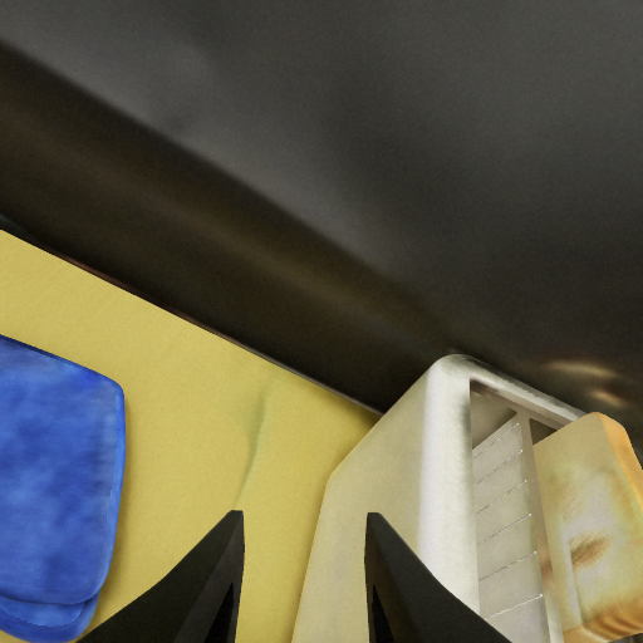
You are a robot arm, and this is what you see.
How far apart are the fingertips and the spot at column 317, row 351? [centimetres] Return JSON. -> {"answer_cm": 30.8}
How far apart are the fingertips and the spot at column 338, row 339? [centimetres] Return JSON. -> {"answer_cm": 29.4}
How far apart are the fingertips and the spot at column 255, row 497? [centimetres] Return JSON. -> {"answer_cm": 25.3}
